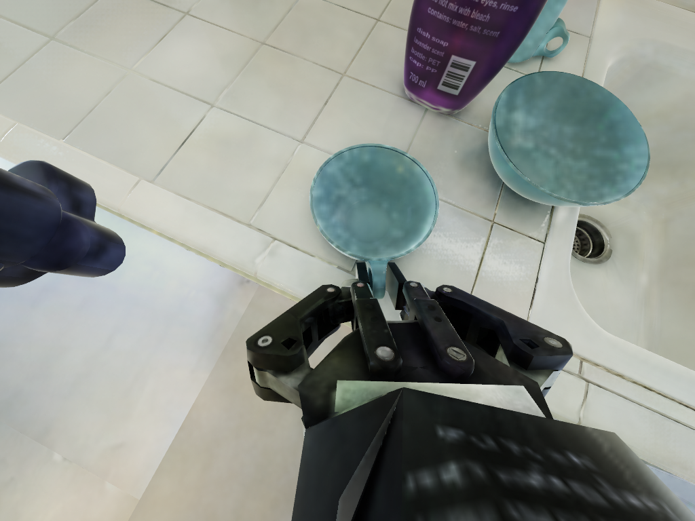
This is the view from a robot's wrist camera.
Please tell me if, in the camera image, the end effector must shift up or down to be aimed at the blue cup at pixel (368, 204).
Answer: up
Whether the blue bowl at pixel (554, 144) is to the gripper's right.
Answer: yes
Looking at this frame, how far are the fingertips from the spot at pixel (589, 133) in cm?
Answer: approximately 27.8 cm
you need to point at the blue bowl at pixel (554, 144) - up or down in your camera picture?
Answer: up
Give the along-axis distance from the fingertip plane to the blue cup at pixel (368, 204). In cm, please.
Answer: approximately 5.8 cm
Which sits nearest the claw tips: the spot at pixel (494, 14) or the spot at pixel (554, 60)?
Answer: the spot at pixel (494, 14)
how far is the blue cup at pixel (368, 204) off the gripper centerline, left or right in cm?
Answer: 0.1 cm left
